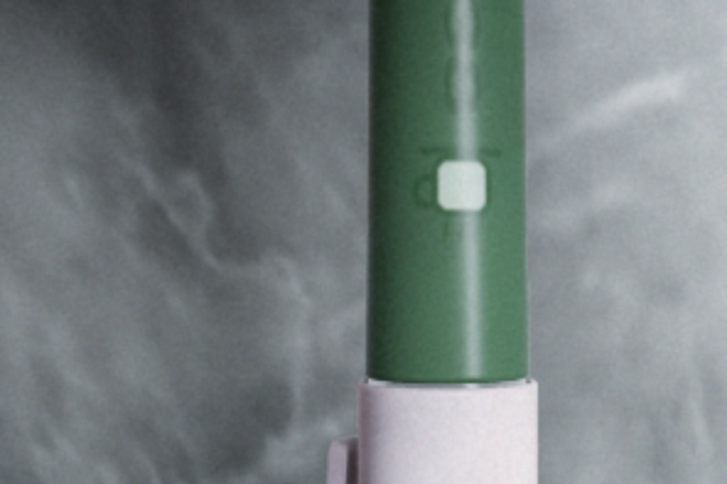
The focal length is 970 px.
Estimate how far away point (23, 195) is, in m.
0.119
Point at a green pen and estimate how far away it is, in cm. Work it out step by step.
Pixel: (458, 337)
Edges: (369, 78), (525, 78)
Apparent span = 525 - 369 = 156 px
Actual span: about 1.1 cm
Distance = focal length * actual span / apparent span = 970 * 1.1 / 156 = 6.8 cm
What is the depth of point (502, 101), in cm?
6.6
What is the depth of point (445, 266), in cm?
6.5
